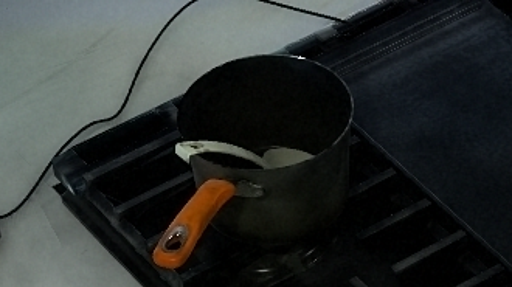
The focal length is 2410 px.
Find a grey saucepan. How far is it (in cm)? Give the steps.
Position in the image: (250, 95)
Opposite edges: (250, 244), (261, 54)
Apparent size = sqrt((261 - 250)^2 + (244 - 54)^2) = 190 px
Real size: about 19.2 cm
Depth = focal length * real size / apparent size = 2410 * 19.2 / 190 = 243.5 cm
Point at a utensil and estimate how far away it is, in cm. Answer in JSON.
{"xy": [269, 157], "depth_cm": 239.1}
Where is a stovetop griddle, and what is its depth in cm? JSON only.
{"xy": [489, 110], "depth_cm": 246.7}
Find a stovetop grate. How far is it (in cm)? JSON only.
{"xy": [132, 210], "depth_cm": 238.8}
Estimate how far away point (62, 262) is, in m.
2.38
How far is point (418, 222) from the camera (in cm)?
237.7
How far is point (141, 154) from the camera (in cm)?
244.0
